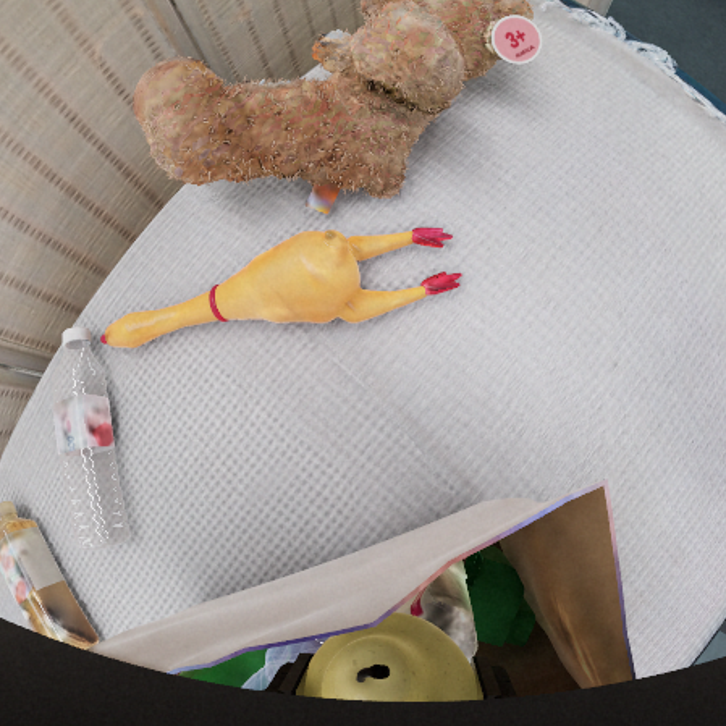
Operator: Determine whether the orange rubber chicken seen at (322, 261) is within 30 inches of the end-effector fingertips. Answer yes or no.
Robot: Yes.
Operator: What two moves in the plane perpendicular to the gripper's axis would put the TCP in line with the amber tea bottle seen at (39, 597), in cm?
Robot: Left: 35.4 centimeters / down: 5.4 centimeters.
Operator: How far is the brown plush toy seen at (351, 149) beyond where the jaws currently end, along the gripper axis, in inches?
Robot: 3.8 inches.
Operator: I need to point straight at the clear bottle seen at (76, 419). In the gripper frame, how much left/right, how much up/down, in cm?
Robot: Left: 28.5 centimeters / up: 11.9 centimeters.
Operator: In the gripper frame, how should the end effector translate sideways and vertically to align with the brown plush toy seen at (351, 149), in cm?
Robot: Left: 3.8 centimeters / up: 32.2 centimeters.
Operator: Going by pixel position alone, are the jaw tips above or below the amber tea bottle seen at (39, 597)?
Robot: Below.
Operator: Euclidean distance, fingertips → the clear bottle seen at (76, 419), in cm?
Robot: 33.5 centimeters.
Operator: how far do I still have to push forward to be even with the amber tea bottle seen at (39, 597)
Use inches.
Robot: 5.0 inches.
